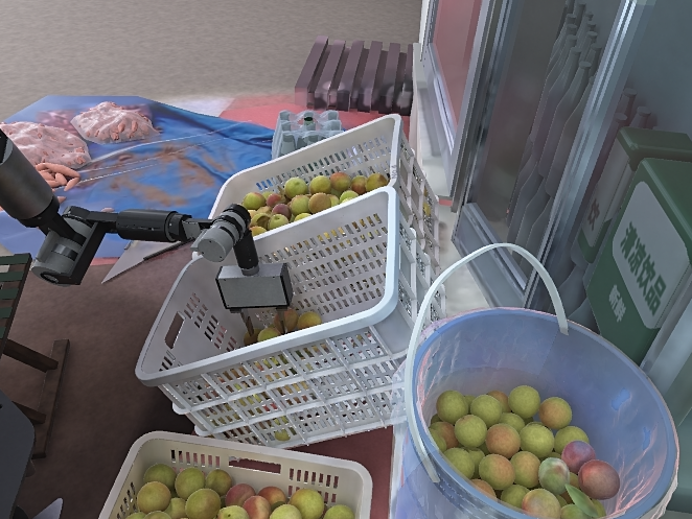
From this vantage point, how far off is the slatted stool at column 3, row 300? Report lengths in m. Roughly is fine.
1.2 m

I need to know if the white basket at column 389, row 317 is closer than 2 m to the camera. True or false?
true

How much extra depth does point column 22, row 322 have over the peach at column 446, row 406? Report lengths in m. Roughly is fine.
0.6 m

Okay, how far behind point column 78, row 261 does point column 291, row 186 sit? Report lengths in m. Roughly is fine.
0.4 m

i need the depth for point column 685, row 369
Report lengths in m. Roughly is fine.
0.8 m

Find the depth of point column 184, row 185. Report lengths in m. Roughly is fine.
2.0 m

